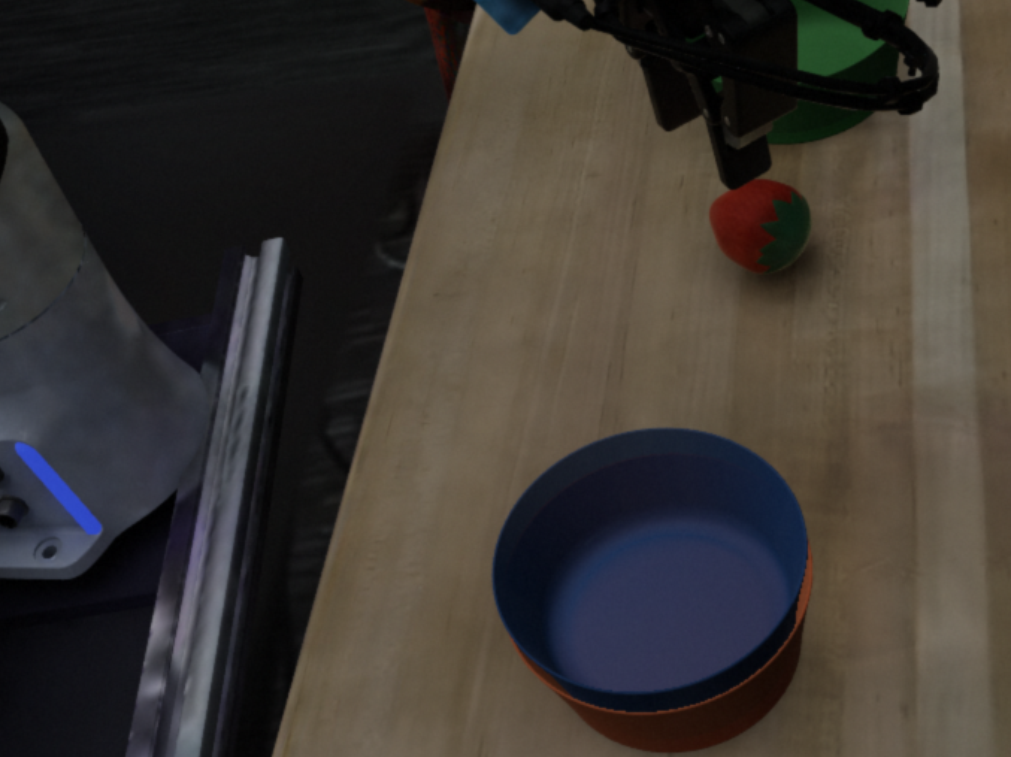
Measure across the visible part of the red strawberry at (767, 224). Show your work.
Actual size ≈ 4.5 cm
Endpoints: (718, 246), (809, 206)
Size in the image = √((809 − 718)² + (246 − 206)²) = 99 px
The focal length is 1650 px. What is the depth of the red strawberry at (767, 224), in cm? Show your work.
Depth = focal length × actual size / size in the image = 1650 × 4.5 / 99 = 75.0 cm
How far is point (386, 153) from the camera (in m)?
2.566
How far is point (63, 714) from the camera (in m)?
0.859
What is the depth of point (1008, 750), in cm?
59.2
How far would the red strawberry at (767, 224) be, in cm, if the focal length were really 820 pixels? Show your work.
Depth = focal length × actual size / size in the image = 820 × 4.5 / 99 = 37.3 cm
